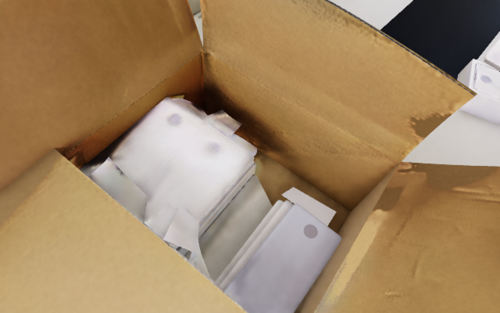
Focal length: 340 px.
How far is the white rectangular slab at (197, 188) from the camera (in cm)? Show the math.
Real span ≈ 8.1 cm
Edge pixels: (170, 160), (214, 205)
Span in pixels = √((214 - 170)² + (205 - 160)²) = 63 px
Depth = focal length · real span / span in pixels = 340 · 8.1 / 63 = 43.7 cm
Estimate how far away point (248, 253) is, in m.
0.423
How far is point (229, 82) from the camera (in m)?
0.494
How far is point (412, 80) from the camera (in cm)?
30.9
